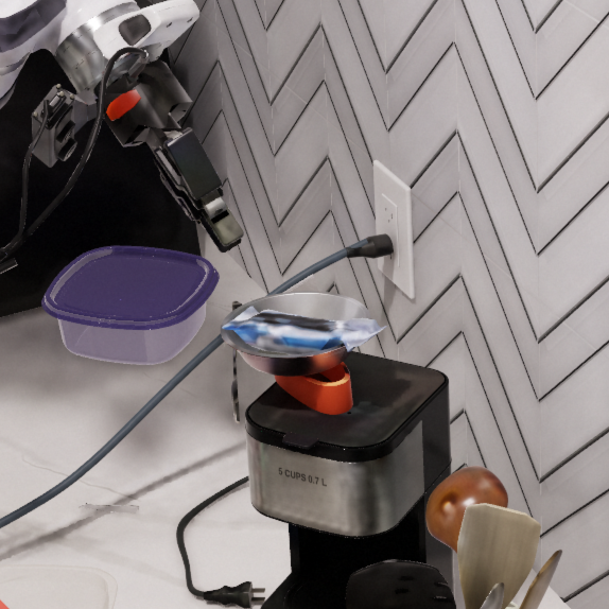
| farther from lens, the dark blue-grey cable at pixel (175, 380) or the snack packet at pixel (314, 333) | the dark blue-grey cable |
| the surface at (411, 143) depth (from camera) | 2.39 m |
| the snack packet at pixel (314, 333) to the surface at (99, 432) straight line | 0.57 m |
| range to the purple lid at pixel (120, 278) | 2.79 m |
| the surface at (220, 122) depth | 2.88 m |
